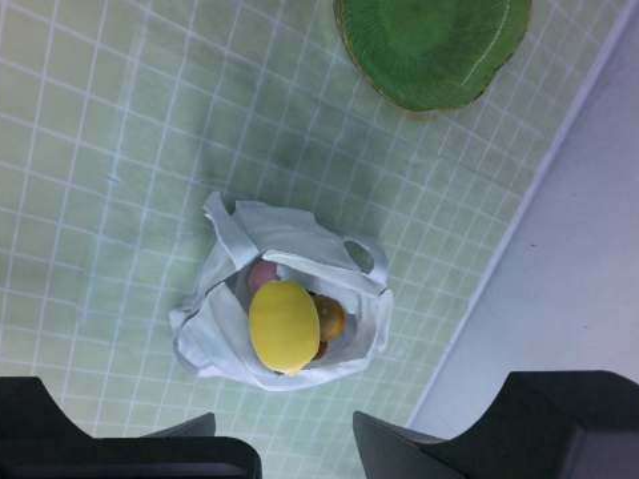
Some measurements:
TCP aim correction toward the surface at (410, 260) - right: 19 centimeters, then up: 0 centimeters
the yellow lemon at pixel (293, 339) depth (from camera) - 19 centimeters
Own-frame vertical fingertip shift toward the surface at (244, 209) - up
hand lateral shift for the white cloth bag at pixel (197, 334) - left: 9 centimeters
the surface at (244, 209) sideways correction - left: 4 centimeters
